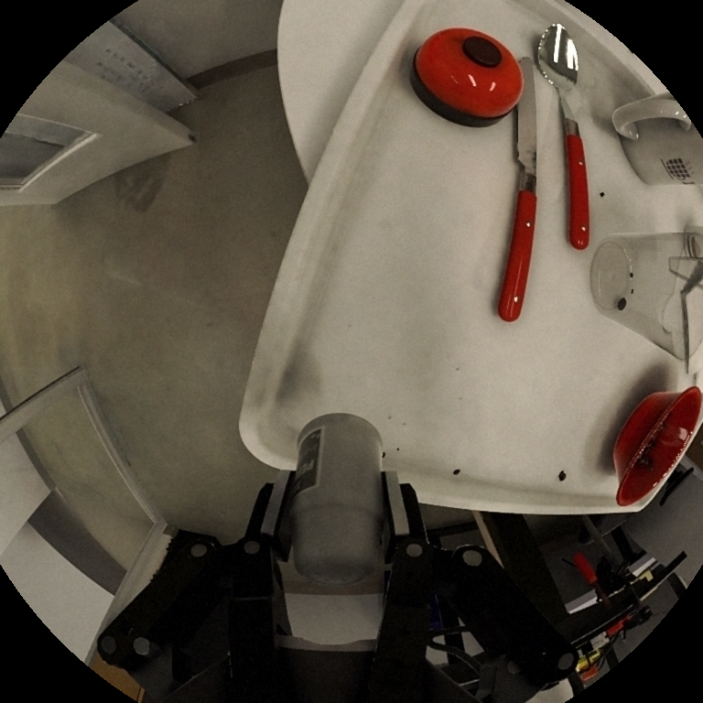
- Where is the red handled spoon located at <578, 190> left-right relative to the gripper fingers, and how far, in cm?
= right: 16.1
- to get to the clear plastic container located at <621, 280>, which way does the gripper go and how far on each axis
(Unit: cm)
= right: 17.8 / up: 9.7 / forward: 3.6
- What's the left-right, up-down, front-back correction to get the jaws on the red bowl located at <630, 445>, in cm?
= right: 29.3 / down: 5.7 / forward: 4.3
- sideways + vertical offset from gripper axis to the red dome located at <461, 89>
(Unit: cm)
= right: 6.4 / up: 19.2
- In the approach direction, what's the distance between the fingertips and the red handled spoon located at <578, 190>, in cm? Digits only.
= 6.6
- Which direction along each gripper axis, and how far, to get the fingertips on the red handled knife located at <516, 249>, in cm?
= right: 10.7 / up: 10.4 / forward: 6.7
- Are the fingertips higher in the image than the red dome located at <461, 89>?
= no
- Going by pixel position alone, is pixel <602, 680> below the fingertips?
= yes
